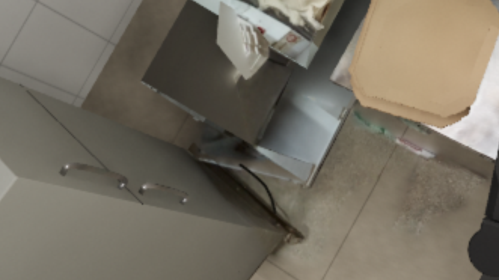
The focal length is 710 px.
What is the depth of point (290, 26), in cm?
288.5
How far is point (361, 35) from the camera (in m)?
2.493
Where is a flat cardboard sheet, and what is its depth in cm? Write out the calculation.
Position in the image: (404, 62)
Opposite edges: (372, 25), (486, 67)
Size in pixels = √((486 - 372)² + (67 - 25)²) = 121 px
Physical size ≈ 42.0 cm
Distance from the camera = focal length · physical size / size in pixels = 710 · 42.0 / 121 = 246.4 cm
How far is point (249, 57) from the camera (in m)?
2.888
